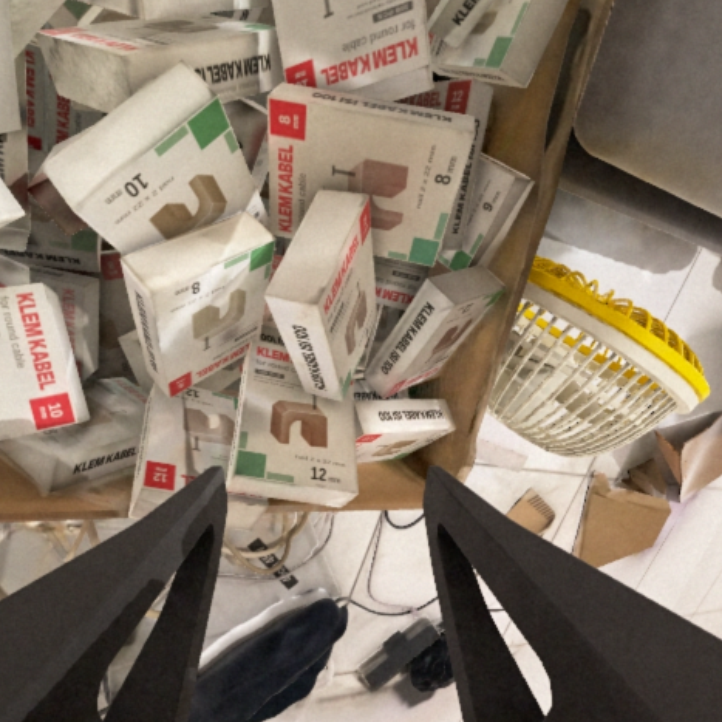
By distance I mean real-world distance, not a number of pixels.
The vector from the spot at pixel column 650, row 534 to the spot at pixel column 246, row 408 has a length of 0.851 m.
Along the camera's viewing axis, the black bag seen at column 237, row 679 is 0.449 m out.
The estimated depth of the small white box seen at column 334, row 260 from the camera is 0.181 m.
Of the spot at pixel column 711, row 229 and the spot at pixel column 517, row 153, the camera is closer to the spot at pixel column 517, row 153.
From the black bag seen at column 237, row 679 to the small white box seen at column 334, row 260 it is 0.502 m.
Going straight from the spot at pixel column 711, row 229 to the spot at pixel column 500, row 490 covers 0.428 m.
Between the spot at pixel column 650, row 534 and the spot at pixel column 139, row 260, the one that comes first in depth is the spot at pixel column 139, row 260.
